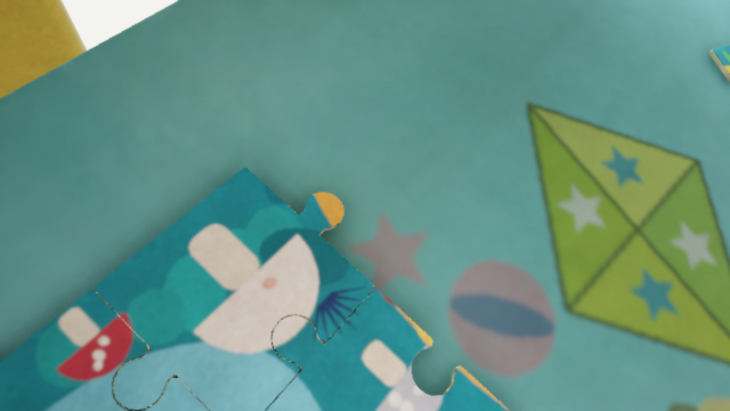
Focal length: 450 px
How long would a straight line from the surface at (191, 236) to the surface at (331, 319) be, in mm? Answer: 39 mm
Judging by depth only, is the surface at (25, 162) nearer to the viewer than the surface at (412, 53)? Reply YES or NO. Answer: YES
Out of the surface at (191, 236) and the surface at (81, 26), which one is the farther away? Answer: the surface at (81, 26)
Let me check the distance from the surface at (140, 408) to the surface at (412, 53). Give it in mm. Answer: 123 mm
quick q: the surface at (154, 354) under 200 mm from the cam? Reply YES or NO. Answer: YES
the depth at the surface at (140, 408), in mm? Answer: 92 mm
